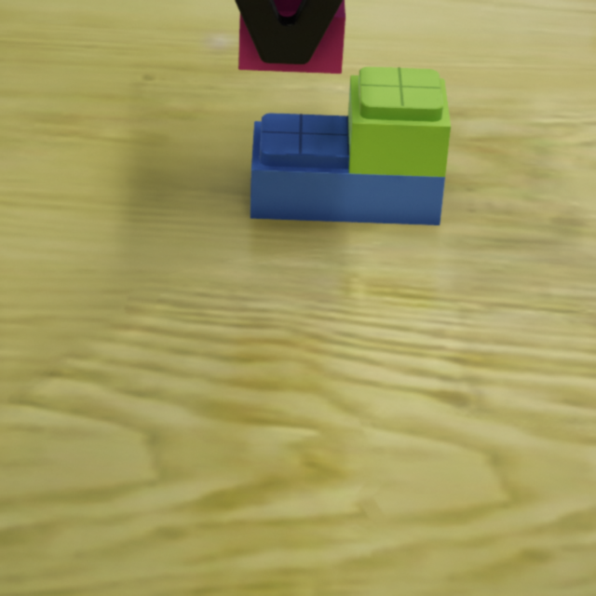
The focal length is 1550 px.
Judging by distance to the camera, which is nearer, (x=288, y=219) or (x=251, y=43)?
(x=251, y=43)

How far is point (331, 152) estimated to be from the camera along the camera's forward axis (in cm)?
50.9

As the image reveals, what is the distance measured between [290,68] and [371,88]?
0.040m

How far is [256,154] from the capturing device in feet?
1.692

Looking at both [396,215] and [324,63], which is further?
[396,215]

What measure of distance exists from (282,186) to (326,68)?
5.1cm

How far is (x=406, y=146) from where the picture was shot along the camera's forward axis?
502 mm

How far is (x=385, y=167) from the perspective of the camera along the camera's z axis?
1.662 ft

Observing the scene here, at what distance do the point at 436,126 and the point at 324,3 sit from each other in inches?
2.53

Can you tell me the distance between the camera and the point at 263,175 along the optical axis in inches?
20.04

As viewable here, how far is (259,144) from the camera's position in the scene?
1.708 feet

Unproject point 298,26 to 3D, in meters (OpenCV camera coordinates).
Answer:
(0.000, -0.081, 0.461)

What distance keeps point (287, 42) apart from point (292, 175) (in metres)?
0.057

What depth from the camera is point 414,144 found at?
501 mm

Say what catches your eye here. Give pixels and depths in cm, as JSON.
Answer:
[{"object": "green square brick", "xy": [379, 128], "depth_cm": 49.8}, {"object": "long blue brick", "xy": [292, 183], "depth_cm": 51.1}]

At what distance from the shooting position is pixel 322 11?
457mm

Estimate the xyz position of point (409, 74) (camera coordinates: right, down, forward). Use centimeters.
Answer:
(3.7, -7.4, 51.3)
